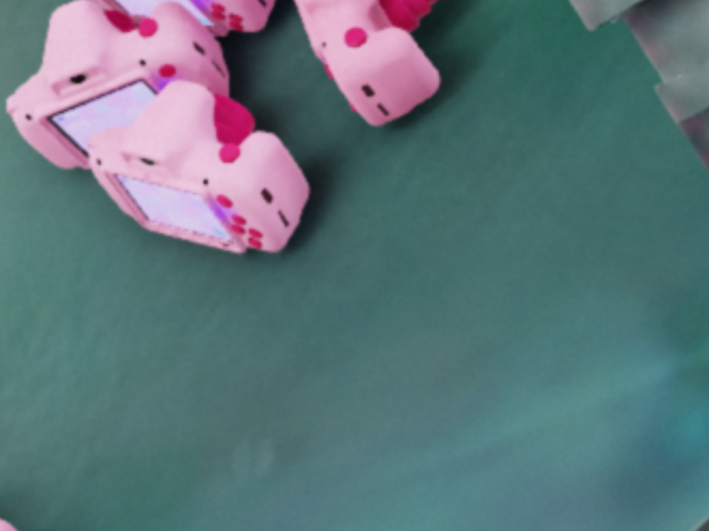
more distant of the spot at (x=195, y=163) / the spot at (x=690, y=5): spot at (x=195, y=163)
the spot at (x=375, y=52) distance from lens (m): 1.36
the spot at (x=680, y=31) distance from lens (m): 0.74
estimated depth of the spot at (x=106, y=131) (m): 1.41
the spot at (x=435, y=90) distance from viewpoint (m): 1.39
measured depth of the spot at (x=138, y=116) (m): 1.43
